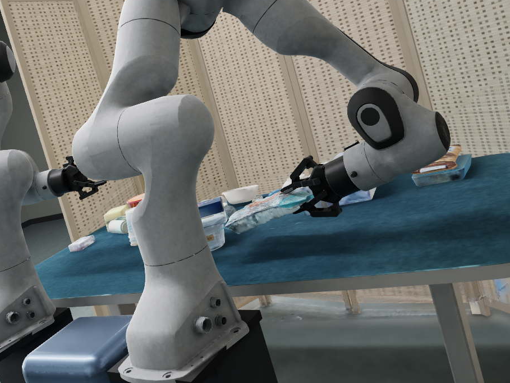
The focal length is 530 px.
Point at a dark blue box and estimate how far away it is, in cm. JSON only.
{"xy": [211, 206], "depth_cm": 136.4}
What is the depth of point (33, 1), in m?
2.171
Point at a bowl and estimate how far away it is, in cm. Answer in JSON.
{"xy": [231, 195], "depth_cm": 170.3}
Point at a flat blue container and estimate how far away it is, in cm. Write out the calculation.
Location: (444, 176)
Edge pixels: (416, 185), (471, 162)
Span in the image = √((471 - 416)² + (185 - 162)²) = 60 px
Real span ≈ 15.4 cm
Distance = focal length × real span / span in the image = 530 × 15.4 / 60 = 136.0 cm
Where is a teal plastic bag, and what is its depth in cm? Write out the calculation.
Location: (281, 207)
Edge pixels: (225, 225), (308, 193)
Span in the image = √((308 - 225)² + (225 - 193)²) = 89 px
Real span ≈ 19.0 cm
Distance = focal length × real span / span in the image = 530 × 19.0 / 89 = 113.1 cm
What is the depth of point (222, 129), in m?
2.615
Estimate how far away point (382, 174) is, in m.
0.963
